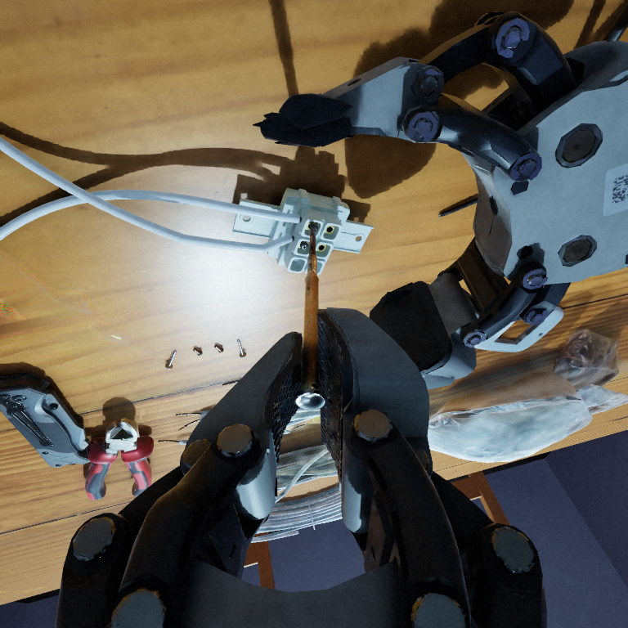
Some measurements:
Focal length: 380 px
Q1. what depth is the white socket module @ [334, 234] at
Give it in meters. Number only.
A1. 0.198

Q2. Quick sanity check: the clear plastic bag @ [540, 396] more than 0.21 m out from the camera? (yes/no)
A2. Yes

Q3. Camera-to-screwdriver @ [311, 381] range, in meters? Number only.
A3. 0.112

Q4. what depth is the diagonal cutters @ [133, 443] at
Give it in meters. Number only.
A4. 0.319

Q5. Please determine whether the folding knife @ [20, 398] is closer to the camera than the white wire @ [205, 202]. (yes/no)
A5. No

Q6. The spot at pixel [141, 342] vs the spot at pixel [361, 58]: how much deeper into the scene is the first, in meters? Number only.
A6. 0.096

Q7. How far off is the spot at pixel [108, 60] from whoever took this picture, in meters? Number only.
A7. 0.144

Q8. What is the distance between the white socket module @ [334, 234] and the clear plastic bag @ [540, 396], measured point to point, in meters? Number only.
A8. 0.285

